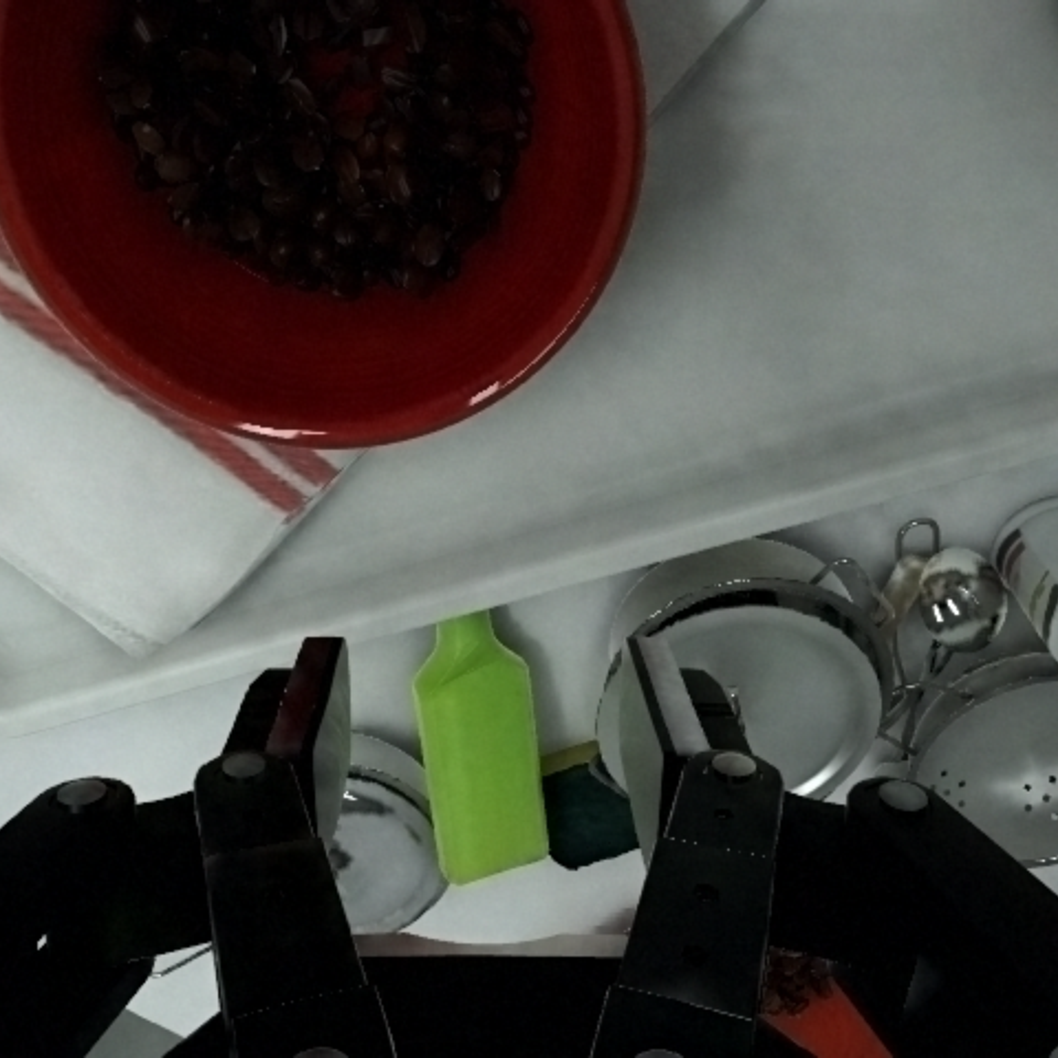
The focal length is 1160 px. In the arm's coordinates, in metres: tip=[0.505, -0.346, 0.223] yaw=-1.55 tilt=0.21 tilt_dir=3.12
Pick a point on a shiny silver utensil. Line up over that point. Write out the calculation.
Shiny silver utensil: pixel (973, 620)
Going straight down, the gripper lands at: (488, 317)
Error right in the image ≈ 0.169 m
Error up in the image ≈ -0.117 m
Image right, in the arm's axes = (cos(yaw), sin(yaw)) = (cos(-1.55), sin(-1.55)) = (0.021, -1.000)
Image up, in the arm's axes = (-sin(yaw), cos(yaw)) = (1.000, 0.021)
Move = error right × image right + error up × image up = 0.169 × (0.021, -1.000) + (-0.117) × (1.000, 0.021) = (-0.113, -0.171) m
Target = tip + move = (0.505, -0.346) + (-0.113, -0.171) = (0.392, -0.517) m
Length of the move = √((-0.113)² + (-0.171)²) = 0.205 m
Already lined up (within 0.02 m)? 0.205 ≥ 0.02, so no
